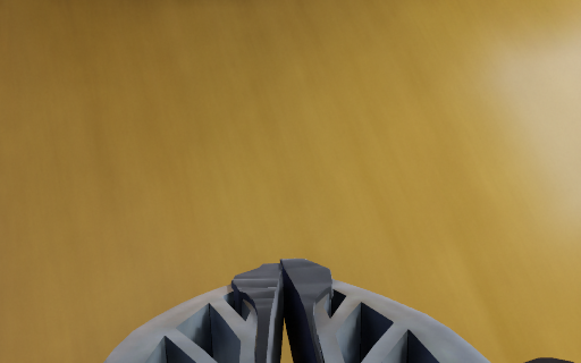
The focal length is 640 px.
Prompt: How far does the surface at <539, 82> sit from the gripper fingertips? (in millimeters) Just the number.
Response: 139

Prompt: how far up or down should you move the gripper, in its own frame, to line up on the surface at <84, 61>? (in millimeters) Just the number. Positive means down.
Response: -33

Prompt: How far do I need to slide sideways to line up with the surface at <84, 61>? (in millimeters) Just the number. Use signs: + is right.
Response: -66

Prompt: does the surface at <514, 277> fall within 40 millimetres of gripper tips
Answer yes or no.
Response: No

Prompt: Along the approach axis only, how far from the fingertips to the surface at <84, 61>? (in millimeters) Just the number.
Response: 114

